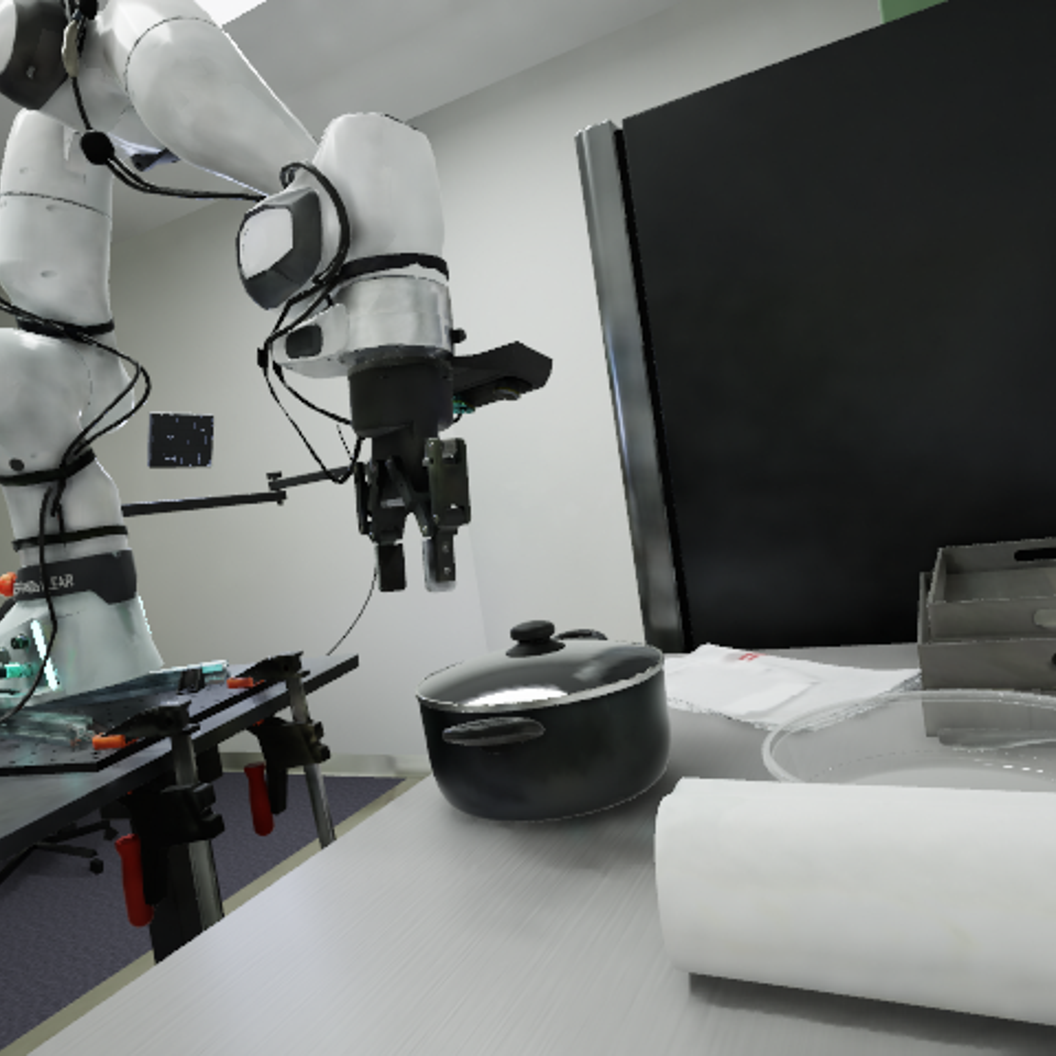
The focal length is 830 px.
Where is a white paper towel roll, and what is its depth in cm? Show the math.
Position in the image: (1043, 894)
Edges: (918, 1005), (927, 787)
Span in pixels = sqrt((927 - 918)^2 + (1005 - 787)^2) = 218 px
Physical span ≈ 10.4 cm
Distance from the camera = focal length * physical span / span in pixels = 830 * 10.4 / 218 = 39.6 cm
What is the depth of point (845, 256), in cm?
118.3
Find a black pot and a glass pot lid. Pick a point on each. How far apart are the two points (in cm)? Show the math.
Black pot: at (500, 749), depth ≈ 68.7 cm
Glass pot lid: at (513, 674), depth ≈ 75.3 cm
Gap across the image ≈ 5.2 cm
Depth gap = 75.3 - 68.7 = 6.6 cm
Total distance = sqrt(gap across the image^2 + depth gap^2) = sqrt(5.2^2 + 6.6^2) = 8.4 cm
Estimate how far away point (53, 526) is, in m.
0.878
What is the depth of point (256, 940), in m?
0.589
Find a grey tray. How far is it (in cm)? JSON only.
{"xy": [1039, 672], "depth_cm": 73.4}
